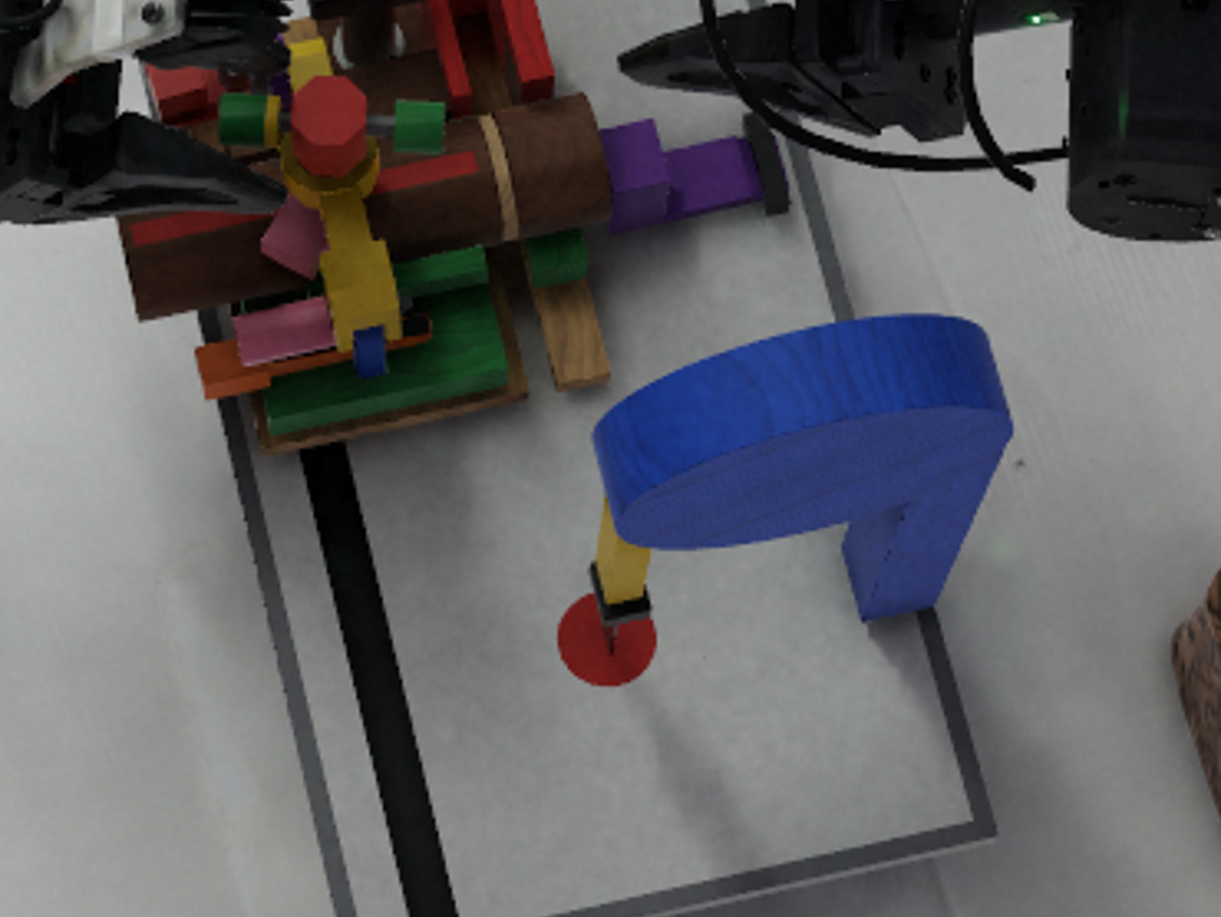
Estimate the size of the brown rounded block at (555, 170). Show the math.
Actual size ≈ 4.5 cm
Edges: (541, 100), (568, 227)
Size in pixels = √((568 - 541)² + (227 - 100)²) = 130 px
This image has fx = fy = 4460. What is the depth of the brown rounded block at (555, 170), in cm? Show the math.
Distance = focal length × actual size / size in pixels = 4460 × 4.5 / 130 = 154.4 cm
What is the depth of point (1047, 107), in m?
1.660
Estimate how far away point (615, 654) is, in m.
1.528
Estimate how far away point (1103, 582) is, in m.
1.605
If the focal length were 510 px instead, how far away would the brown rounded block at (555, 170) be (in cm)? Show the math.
Distance = focal length × actual size / size in pixels = 510 × 4.5 / 130 = 17.7 cm
